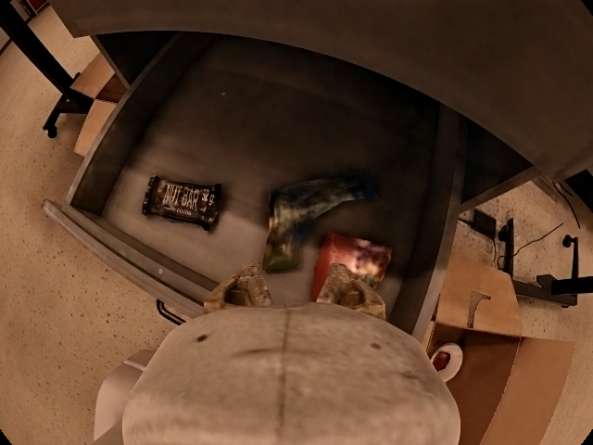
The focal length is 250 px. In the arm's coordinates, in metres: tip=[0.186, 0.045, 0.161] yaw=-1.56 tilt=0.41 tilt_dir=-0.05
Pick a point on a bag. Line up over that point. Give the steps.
Bag: at (322, 195)
Going straight down, the gripper lands at: (292, 275)
Offset right in the image ≈ 0.039 m
Offset up in the image ≈ 0.104 m
Image right, in the arm's axes = (cos(yaw), sin(yaw)) = (cos(-1.56), sin(-1.56)) = (0.011, -1.000)
Image up, in the arm's axes = (-sin(yaw), cos(yaw)) = (1.000, 0.011)
Move = offset right × image right + offset up × image up = 0.039 × (0.011, -1.000) + 0.104 × (1.000, 0.011) = (0.104, -0.038) m
Goal = tip + move = (0.186, 0.045) + (0.104, -0.038) = (0.290, 0.007) m
Length of the move = √(0.104² + (-0.038)²) = 0.111 m
Lined up already (within 0.02 m)? 0.111 ≥ 0.02, so no
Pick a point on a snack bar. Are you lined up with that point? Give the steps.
Snack bar: at (164, 201)
Going straight down, the gripper lands at: (292, 275)
Offset right in the image ≈ -0.192 m
Offset up in the image ≈ 0.101 m
Image right, in the arm's axes = (cos(yaw), sin(yaw)) = (cos(-1.56), sin(-1.56)) = (0.011, -1.000)
Image up, in the arm's axes = (-sin(yaw), cos(yaw)) = (1.000, 0.011)
Move = offset right × image right + offset up × image up = -0.192 × (0.011, -1.000) + 0.101 × (1.000, 0.011) = (0.099, 0.193) m
Goal = tip + move = (0.186, 0.045) + (0.099, 0.193) = (0.285, 0.238) m
Length of the move = √(0.099² + 0.193²) = 0.217 m
Lined up (within 0.02 m)? 0.217 ≥ 0.02, so no
